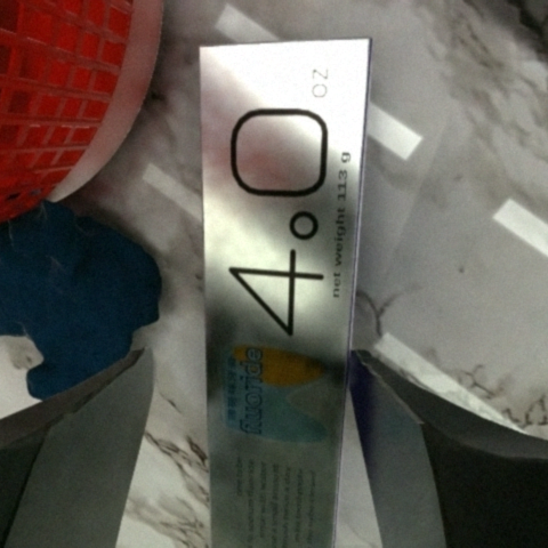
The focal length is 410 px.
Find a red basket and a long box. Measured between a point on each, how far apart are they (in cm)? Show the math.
Red basket: pixel (86, 90), depth ≈ 11.9 cm
Long box: pixel (255, 114), depth ≈ 11.1 cm
Offset across the image ≈ 5.1 cm
Depth offset = 11.9 − 11.1 = 0.8 cm
Total distance = √(offset across the image² + depth offset²) = √(5.1² + 0.8²) = 5.2 cm
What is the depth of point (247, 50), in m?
0.108
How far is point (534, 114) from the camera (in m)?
0.130
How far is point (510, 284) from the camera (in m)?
0.144
